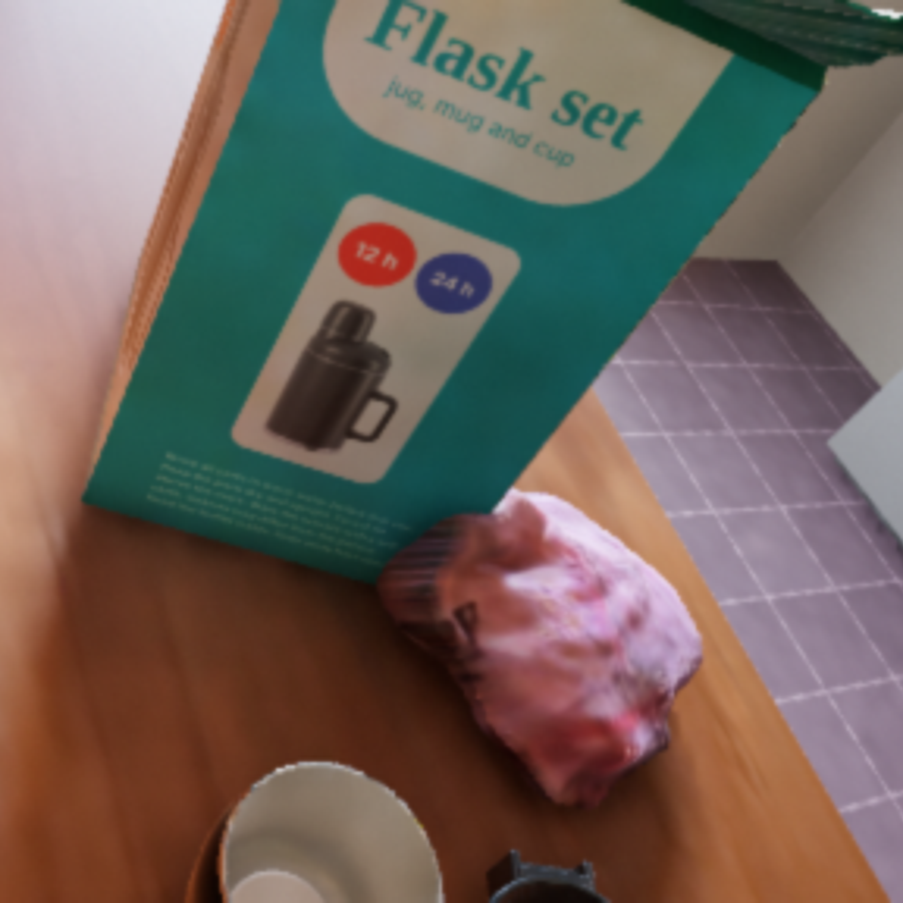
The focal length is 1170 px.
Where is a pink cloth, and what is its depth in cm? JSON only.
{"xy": [512, 609], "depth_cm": 46.8}
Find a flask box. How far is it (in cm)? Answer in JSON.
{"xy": [487, 195], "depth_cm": 36.9}
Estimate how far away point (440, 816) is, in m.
0.452
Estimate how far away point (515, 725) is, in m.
0.470
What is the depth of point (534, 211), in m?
0.372
